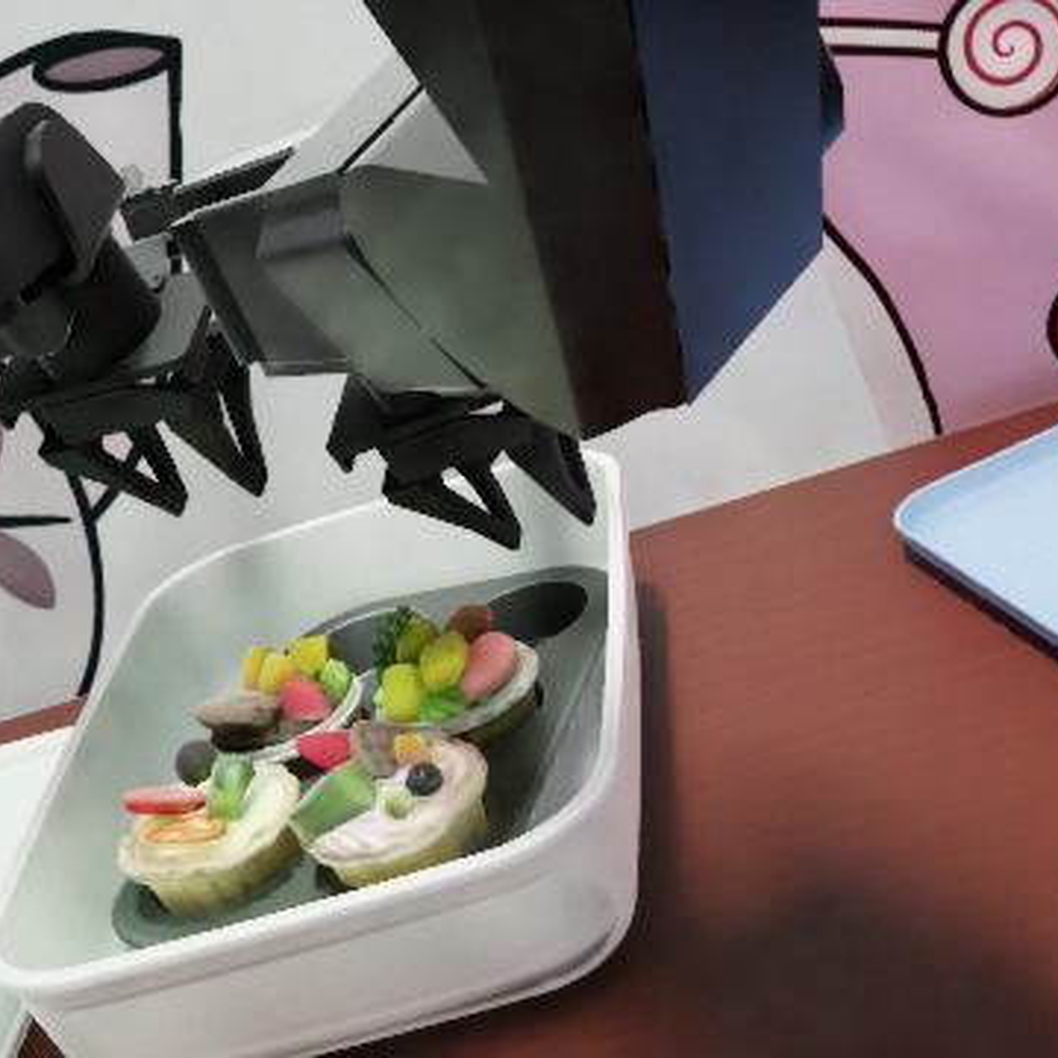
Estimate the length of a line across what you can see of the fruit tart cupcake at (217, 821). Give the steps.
True size ~ 7.4 cm
Opposite edges: (144, 884), (281, 766)
Apparent size = sqrt((281 - 144)**2 + (884 - 766)**2) = 181 px
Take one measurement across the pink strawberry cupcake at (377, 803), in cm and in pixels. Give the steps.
True size ~ 6.9 cm
Opposite edges: (297, 803), (481, 803)
Apparent size = 481 - 297 = 184 px
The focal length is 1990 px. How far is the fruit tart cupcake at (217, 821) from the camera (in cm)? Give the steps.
Depth = focal length * true size / apparent size = 1990 * 7.4 / 181 = 81.4 cm
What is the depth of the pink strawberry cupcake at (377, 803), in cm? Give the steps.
Depth = focal length * true size / apparent size = 1990 * 6.9 / 184 = 74.6 cm
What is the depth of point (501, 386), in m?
0.549
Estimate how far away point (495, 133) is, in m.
0.423
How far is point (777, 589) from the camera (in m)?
0.938
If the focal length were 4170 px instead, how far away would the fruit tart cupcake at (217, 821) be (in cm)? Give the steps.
Depth = focal length * true size / apparent size = 4170 * 7.4 / 181 = 170.5 cm
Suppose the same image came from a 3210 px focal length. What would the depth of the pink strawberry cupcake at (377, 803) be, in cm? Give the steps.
Depth = focal length * true size / apparent size = 3210 * 6.9 / 184 = 120.4 cm
